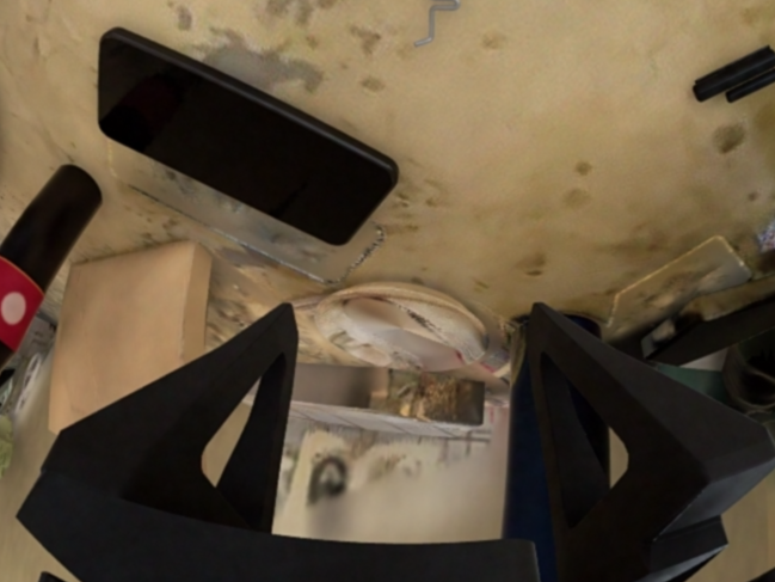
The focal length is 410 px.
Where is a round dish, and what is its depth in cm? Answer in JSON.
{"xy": [383, 330], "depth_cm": 33.9}
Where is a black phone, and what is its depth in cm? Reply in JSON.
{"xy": [136, 86], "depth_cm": 16.8}
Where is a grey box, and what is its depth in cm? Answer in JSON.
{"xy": [369, 390], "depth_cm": 40.2}
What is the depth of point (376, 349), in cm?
37.2
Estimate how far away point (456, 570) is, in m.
0.033
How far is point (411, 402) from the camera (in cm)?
39.0
